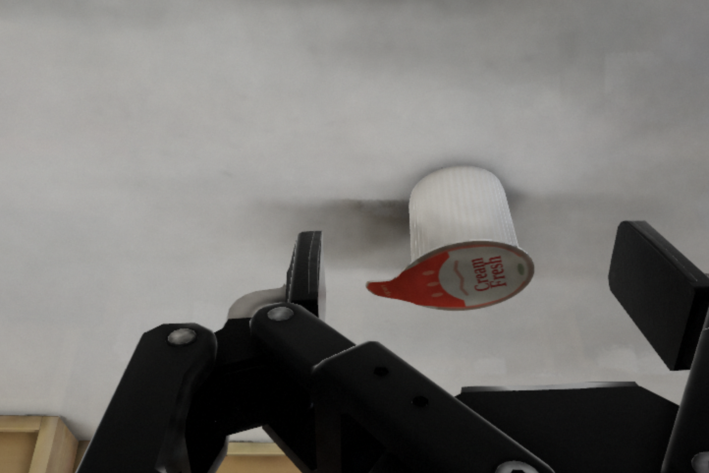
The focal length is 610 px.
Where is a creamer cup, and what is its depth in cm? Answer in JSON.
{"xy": [447, 276], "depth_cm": 16.4}
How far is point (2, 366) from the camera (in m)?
0.267
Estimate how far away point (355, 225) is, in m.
0.192
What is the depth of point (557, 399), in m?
0.099
